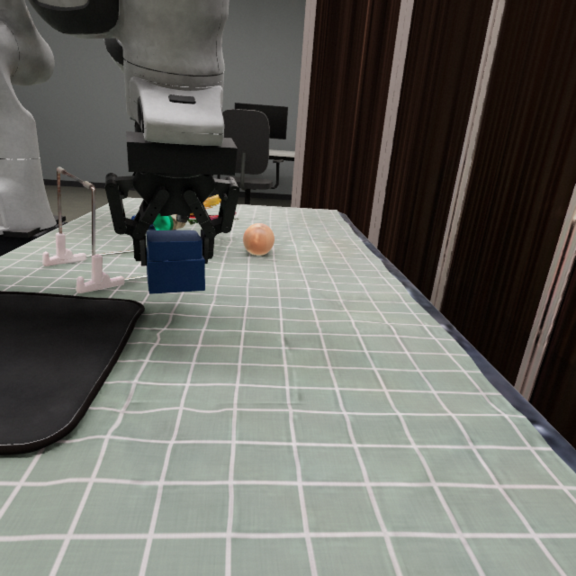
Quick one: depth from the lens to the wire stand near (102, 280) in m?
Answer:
0.602m.
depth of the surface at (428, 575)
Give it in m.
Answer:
0.241m.
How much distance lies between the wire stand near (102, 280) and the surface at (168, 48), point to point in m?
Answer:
0.361m.
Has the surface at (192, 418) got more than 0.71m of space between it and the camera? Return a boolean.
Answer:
False
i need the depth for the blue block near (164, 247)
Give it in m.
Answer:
0.469m.
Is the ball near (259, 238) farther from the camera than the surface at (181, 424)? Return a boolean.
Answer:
True
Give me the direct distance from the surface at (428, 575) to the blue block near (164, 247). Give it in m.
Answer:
0.377m.
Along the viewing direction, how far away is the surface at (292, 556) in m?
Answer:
0.245m.
